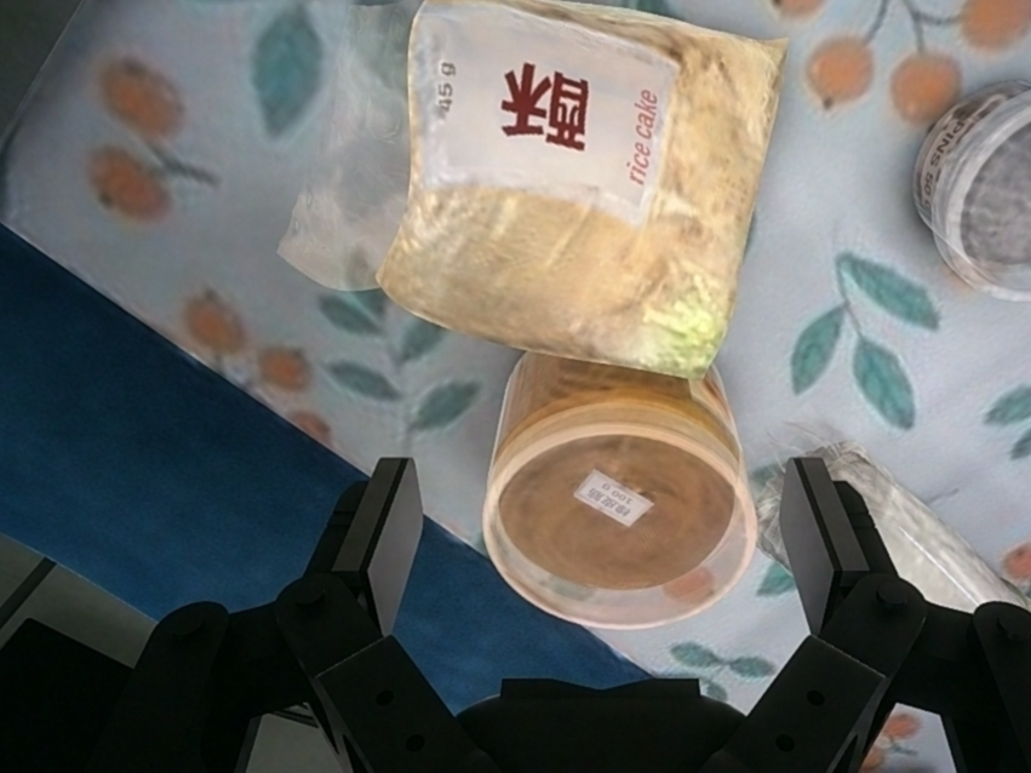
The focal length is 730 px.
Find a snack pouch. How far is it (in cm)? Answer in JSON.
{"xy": [602, 181], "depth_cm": 16.5}
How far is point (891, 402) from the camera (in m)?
0.274
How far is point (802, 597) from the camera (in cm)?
15.4
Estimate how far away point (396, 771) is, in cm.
9.5
